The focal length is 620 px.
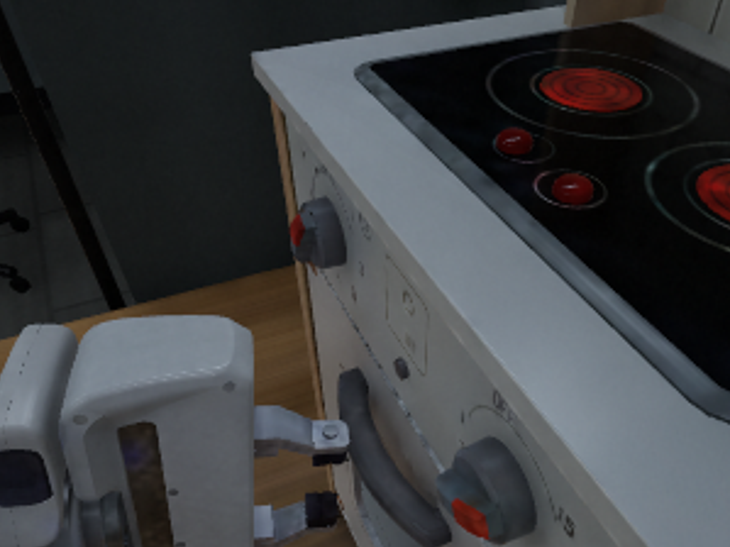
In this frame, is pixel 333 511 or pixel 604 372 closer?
pixel 604 372

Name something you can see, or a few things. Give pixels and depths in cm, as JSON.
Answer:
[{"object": "stove knob", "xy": [474, 496], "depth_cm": 21.5}]

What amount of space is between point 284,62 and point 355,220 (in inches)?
4.55

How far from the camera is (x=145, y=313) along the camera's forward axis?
929 mm

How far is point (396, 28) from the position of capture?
2.812 feet

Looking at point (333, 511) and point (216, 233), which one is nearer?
point (333, 511)

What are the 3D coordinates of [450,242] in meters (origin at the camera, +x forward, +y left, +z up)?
(0.236, -0.034, 0.009)

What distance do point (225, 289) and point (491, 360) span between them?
31.92 inches

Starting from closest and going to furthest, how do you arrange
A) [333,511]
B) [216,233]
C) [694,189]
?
[694,189], [333,511], [216,233]

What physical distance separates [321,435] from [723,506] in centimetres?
19.8

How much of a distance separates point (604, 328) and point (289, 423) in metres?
0.164

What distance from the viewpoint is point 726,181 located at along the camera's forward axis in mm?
257

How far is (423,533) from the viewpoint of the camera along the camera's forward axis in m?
0.300

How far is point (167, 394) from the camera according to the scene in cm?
24.7

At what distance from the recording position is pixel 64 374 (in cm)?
26.8

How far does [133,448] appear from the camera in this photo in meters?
0.271

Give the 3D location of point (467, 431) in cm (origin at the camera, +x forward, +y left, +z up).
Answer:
(25.1, -4.4, -6.8)

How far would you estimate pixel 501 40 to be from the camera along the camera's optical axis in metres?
0.389
